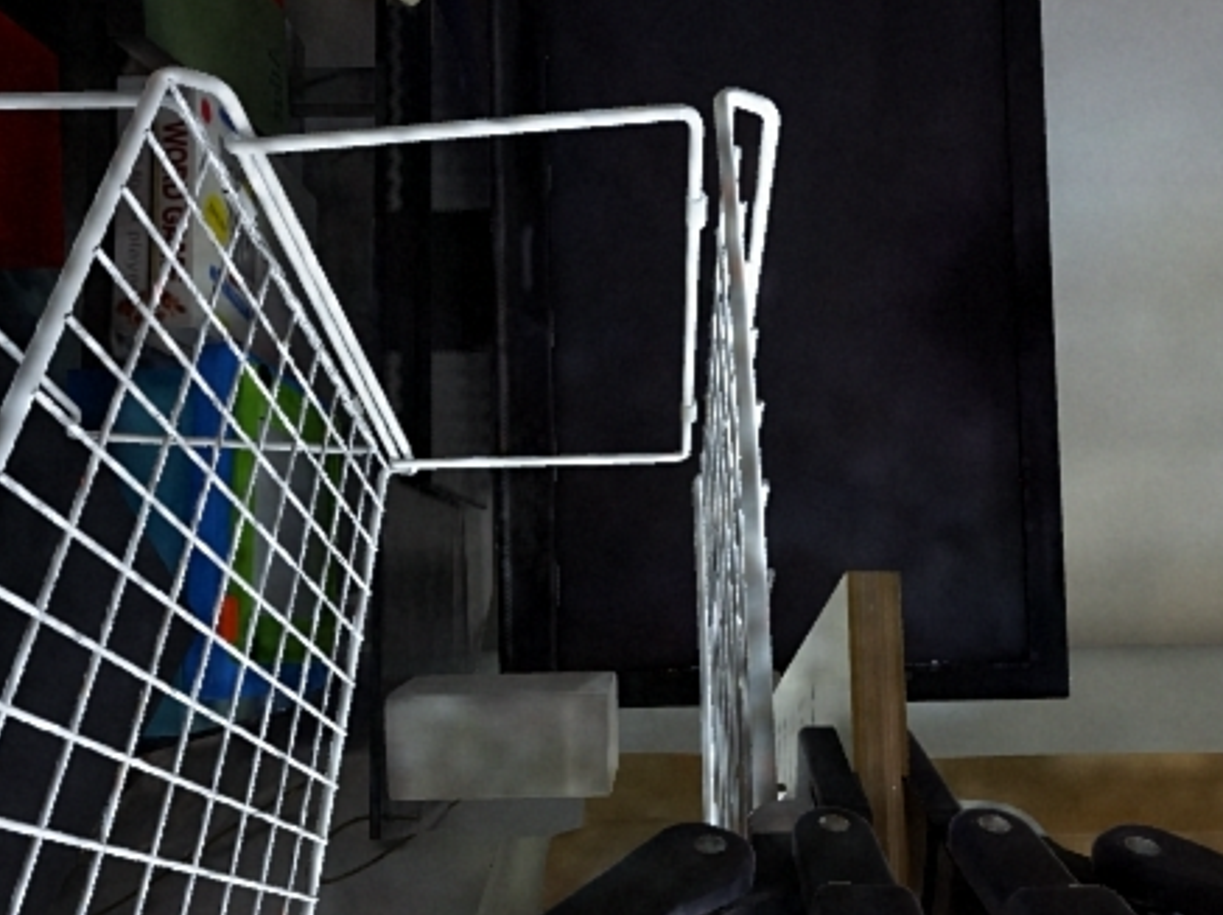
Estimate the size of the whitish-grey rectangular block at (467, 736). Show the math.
Physical span ≈ 20.9 cm
Edges: (386, 738), (618, 733)
Apparent span = √((618 − 386)² + (738 − 733)²) = 232 px
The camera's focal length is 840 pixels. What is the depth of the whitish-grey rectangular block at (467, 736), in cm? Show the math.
Depth = focal length × physical span ÷ apparent span = 840 × 20.9 ÷ 232 = 75.7 cm
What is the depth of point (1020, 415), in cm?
92.3
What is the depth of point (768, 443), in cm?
93.9
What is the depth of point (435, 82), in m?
0.886
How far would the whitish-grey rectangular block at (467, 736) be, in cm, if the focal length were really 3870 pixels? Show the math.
Depth = focal length × physical span ÷ apparent span = 3870 × 20.9 ÷ 232 = 348.6 cm
